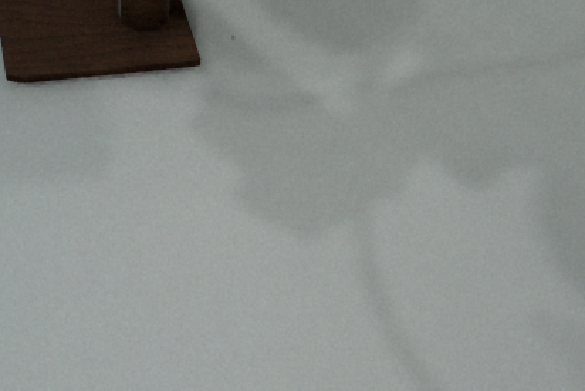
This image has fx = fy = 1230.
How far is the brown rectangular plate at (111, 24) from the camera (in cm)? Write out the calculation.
True span ≈ 5.1 cm
Endpoints: (0, 37), (185, 16)
Span in pixels = √((185 - 0)² + (37 - 16)²) = 186 px
Depth = focal length × true span / span in pixels = 1230 × 5.1 / 186 = 33.7 cm
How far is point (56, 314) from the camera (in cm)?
26.1
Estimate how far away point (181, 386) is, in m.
0.249
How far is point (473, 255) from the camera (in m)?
0.281
